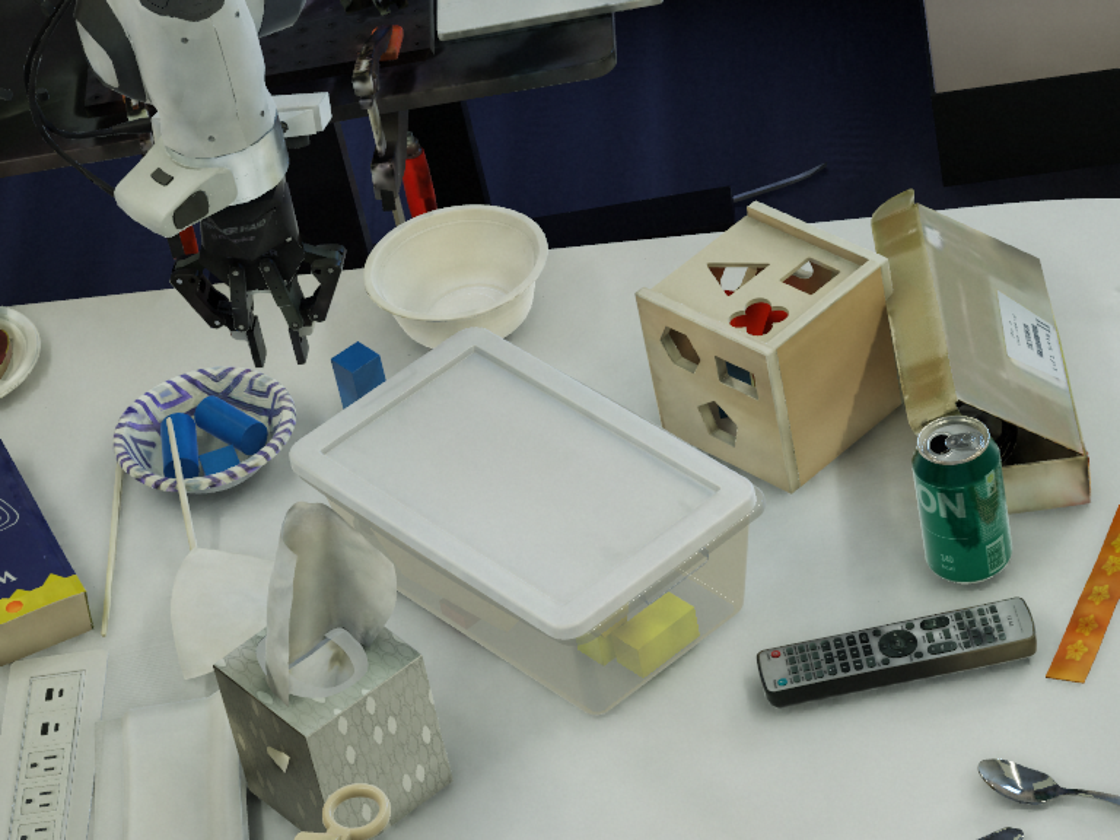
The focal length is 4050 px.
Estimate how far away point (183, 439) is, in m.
3.27
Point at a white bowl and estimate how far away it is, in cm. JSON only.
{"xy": [503, 254], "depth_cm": 340.4}
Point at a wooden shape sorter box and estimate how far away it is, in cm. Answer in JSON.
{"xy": [776, 425], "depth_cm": 309.8}
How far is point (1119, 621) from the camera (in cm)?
296.6
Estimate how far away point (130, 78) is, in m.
2.97
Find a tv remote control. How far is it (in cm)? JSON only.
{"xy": [859, 673], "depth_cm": 293.8}
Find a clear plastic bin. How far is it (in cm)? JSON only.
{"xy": [632, 649], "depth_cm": 295.8}
